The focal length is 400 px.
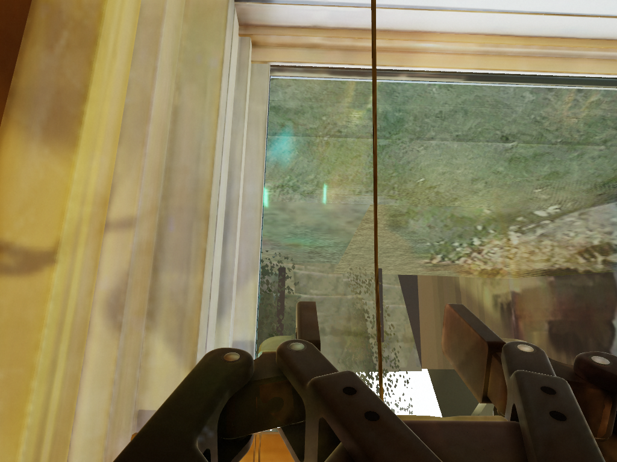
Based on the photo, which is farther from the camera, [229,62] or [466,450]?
[229,62]

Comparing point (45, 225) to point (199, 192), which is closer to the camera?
point (45, 225)

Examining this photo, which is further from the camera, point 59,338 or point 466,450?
point 59,338

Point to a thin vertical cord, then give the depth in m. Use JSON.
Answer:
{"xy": [374, 19], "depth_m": 0.188}

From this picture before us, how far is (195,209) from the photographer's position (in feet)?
0.820

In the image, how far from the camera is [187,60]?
277 mm

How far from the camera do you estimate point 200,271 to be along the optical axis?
240mm

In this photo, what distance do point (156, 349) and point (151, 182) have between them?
0.314 ft

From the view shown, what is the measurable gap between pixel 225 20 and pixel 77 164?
16.6 centimetres

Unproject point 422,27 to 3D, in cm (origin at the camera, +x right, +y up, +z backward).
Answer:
(9.5, 17.0, -33.6)

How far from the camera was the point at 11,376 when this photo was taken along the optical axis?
0.514 feet

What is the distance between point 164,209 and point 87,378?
103mm

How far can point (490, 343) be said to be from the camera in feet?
0.418

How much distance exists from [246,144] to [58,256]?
0.612ft

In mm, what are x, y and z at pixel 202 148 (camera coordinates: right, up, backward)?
(-69, 53, -261)

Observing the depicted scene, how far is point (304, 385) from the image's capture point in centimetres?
9.9

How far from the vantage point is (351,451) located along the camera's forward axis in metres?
0.077

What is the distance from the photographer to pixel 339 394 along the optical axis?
0.288ft
